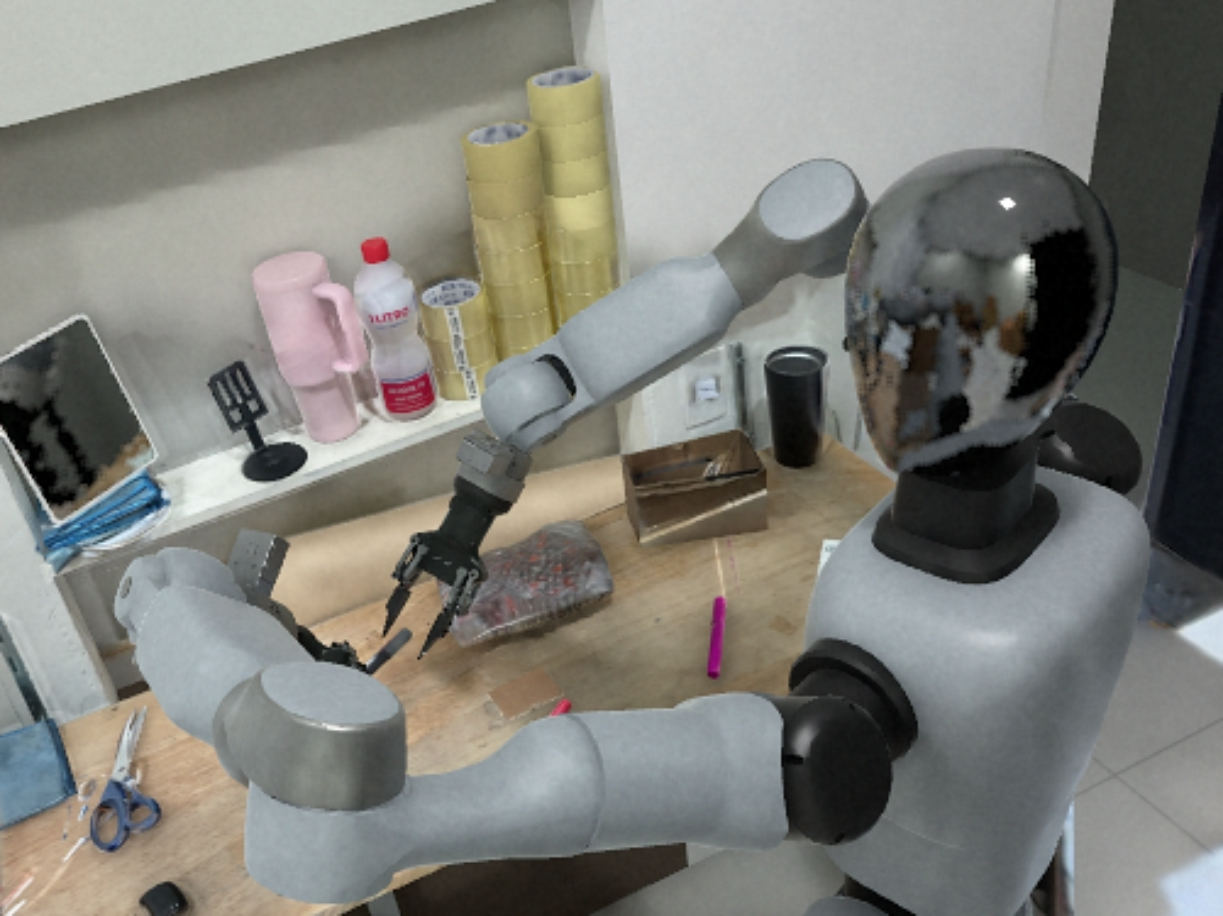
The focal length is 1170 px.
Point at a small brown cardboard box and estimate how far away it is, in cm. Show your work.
Location: (670, 477)
Edge pixels: (624, 497), (766, 477)
Size in pixels = √((766 − 624)² + (497 − 477)²) = 143 px
Real size ≈ 19.8 cm
Distance = focal length × real size / size in pixels = 1170 × 19.8 / 143 = 162.0 cm
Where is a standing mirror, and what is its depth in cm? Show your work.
Location: (59, 421)
Edge pixels: (24, 343), (107, 493)
Size in pixels = √((107 − 24)² + (493 − 343)²) = 171 px
Real size ≈ 21.0 cm
Distance = focal length × real size / size in pixels = 1170 × 21.0 / 171 = 143.7 cm
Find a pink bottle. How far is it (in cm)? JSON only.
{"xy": [321, 379], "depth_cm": 149.5}
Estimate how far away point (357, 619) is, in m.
1.59
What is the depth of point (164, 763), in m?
1.42
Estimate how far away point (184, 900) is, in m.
1.22
